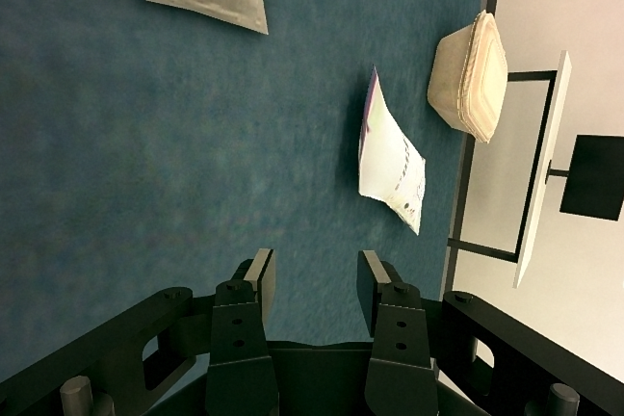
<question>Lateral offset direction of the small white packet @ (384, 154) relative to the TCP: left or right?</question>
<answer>right</answer>
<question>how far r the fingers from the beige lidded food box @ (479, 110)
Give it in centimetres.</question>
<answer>39.2 cm</answer>
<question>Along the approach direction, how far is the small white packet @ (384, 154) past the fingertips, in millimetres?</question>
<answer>187 mm</answer>
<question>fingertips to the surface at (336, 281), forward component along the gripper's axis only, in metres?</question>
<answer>0.194 m</answer>
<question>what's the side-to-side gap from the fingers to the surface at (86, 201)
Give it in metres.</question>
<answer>0.111 m left</answer>
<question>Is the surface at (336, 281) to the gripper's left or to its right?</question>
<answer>right</answer>
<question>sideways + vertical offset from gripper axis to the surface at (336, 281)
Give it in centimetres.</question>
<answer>2.3 cm right, 9.4 cm down</answer>
